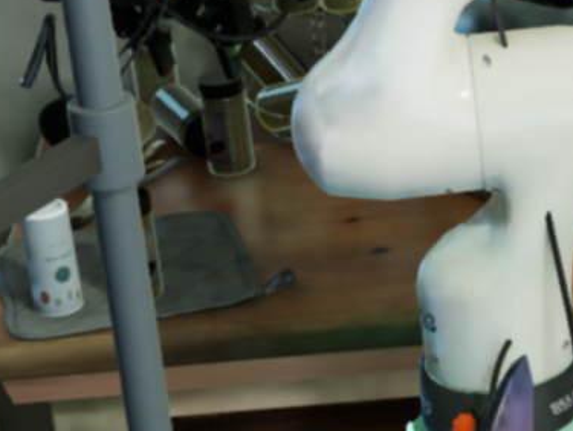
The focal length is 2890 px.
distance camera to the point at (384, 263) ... 245 centimeters.
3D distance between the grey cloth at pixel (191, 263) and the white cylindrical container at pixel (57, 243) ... 15 centimeters.
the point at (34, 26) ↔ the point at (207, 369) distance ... 56 centimeters.
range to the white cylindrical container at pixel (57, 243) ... 239 centimeters.
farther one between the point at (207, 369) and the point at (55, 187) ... The point at (207, 369).
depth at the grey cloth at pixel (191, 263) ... 249 centimeters.
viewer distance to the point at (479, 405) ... 207 centimeters.
